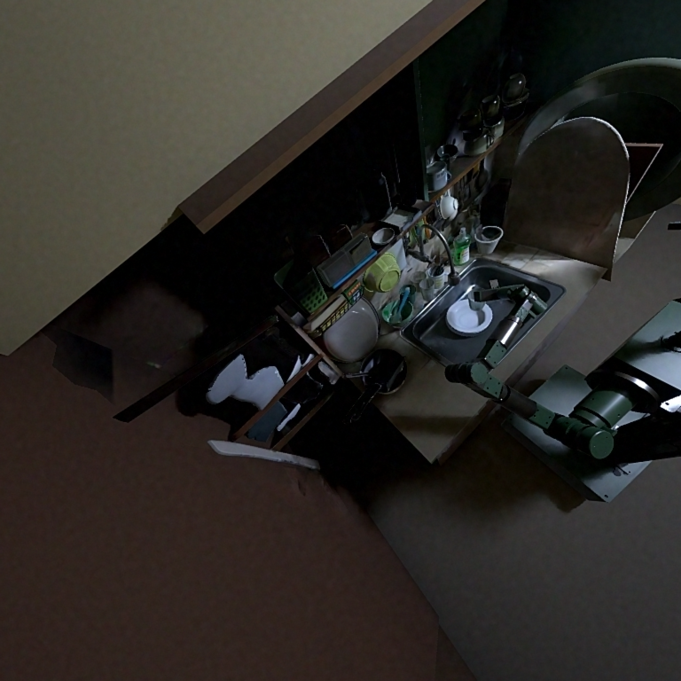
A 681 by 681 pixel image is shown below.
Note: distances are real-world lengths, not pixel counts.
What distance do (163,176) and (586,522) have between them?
2313 mm

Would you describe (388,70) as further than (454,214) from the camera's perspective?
No

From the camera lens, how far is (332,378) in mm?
1176

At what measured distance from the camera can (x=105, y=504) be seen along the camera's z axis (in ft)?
1.577

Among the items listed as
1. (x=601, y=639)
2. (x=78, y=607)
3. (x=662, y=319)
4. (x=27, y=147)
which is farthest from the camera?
(x=601, y=639)

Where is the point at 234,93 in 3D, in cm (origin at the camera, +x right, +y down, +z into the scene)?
(-24.0, -55.9, 53.8)

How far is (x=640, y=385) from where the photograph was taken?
685 mm

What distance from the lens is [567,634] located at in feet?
3.700

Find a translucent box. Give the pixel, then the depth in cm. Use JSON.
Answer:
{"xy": [332, 272], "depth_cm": 76.6}

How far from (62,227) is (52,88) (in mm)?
231

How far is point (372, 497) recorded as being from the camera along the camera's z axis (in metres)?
1.690

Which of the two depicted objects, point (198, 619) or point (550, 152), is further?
point (550, 152)

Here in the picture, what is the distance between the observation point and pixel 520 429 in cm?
138.3

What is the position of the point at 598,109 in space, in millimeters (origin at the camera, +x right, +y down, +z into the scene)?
(911, -814, 838)

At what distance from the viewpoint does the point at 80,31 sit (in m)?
0.393

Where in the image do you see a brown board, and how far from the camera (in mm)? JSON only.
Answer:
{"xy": [585, 195], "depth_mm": 904}

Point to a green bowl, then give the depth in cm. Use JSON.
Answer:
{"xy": [405, 316], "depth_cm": 123.6}

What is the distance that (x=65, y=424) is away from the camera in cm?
53.5

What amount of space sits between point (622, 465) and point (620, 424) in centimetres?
21.4

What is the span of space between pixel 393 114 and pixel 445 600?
89.43 inches
